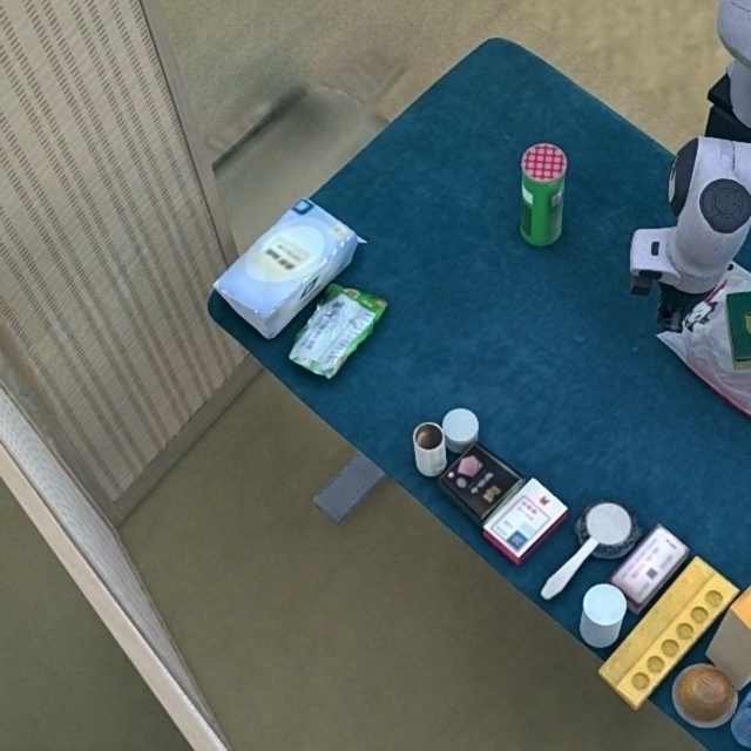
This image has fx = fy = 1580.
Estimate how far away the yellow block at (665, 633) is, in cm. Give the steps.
True size ≈ 22.6 cm
Endpoints: (616, 692), (719, 572)
Apparent size = √((719 - 616)² + (692 - 572)²) = 158 px
Depth = focal length · true size / apparent size = 1580 · 22.6 / 158 = 226.0 cm
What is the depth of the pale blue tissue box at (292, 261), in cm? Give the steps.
True size ≈ 20.7 cm
Endpoints: (239, 314), (336, 219)
Apparent size = √((336 - 239)² + (314 - 219)²) = 136 px
Depth = focal length · true size / apparent size = 1580 · 20.7 / 136 = 240.5 cm
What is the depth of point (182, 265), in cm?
270.6
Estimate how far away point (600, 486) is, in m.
2.316
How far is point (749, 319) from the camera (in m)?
2.308
